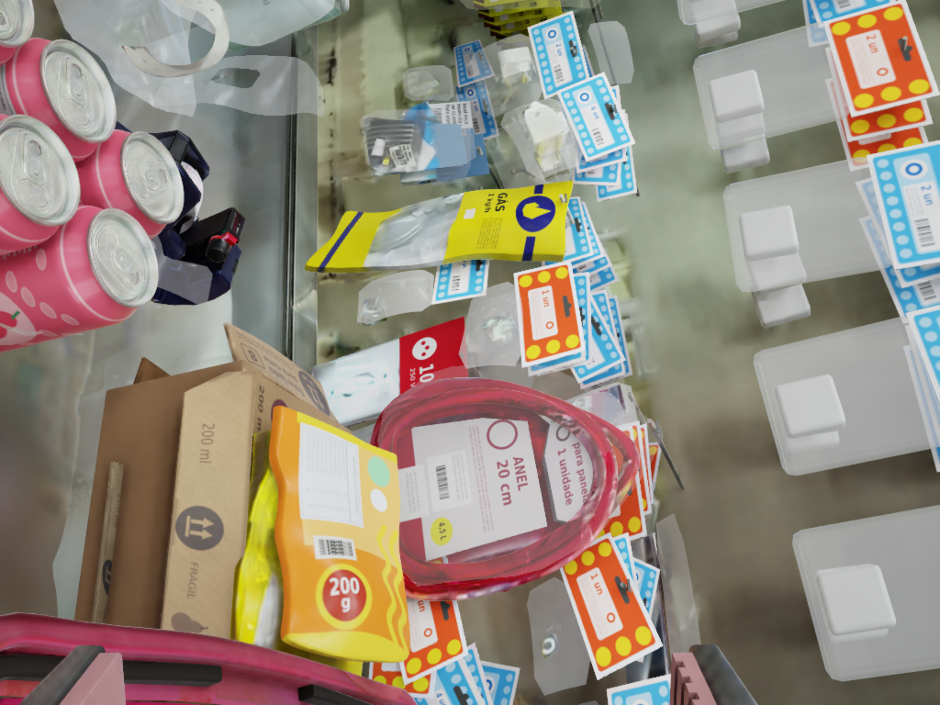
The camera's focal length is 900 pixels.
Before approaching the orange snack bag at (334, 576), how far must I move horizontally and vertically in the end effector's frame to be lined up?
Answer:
7.5cm to the left, 16.9cm down
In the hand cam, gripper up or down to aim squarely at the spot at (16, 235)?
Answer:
up
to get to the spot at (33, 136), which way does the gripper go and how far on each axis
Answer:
20.1cm to the left, 10.0cm up, 31.1cm forward
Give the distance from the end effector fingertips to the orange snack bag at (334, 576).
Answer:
43.7cm
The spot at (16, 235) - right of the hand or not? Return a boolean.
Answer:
false
